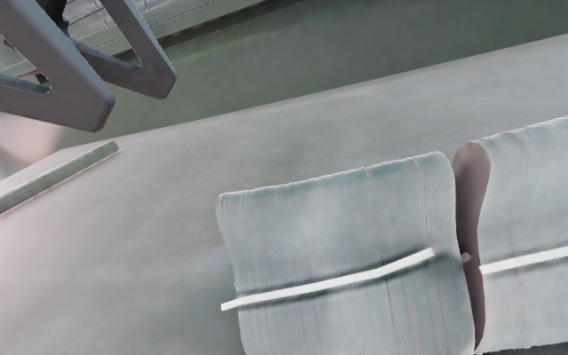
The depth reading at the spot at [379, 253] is 11 cm.
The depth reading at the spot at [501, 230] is 10 cm.
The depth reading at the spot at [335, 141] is 31 cm.
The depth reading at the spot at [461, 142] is 24 cm.
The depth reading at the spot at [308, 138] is 34 cm.
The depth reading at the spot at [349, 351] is 10 cm.
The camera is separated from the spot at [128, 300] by 18 cm.
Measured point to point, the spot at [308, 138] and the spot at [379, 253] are 24 cm apart.
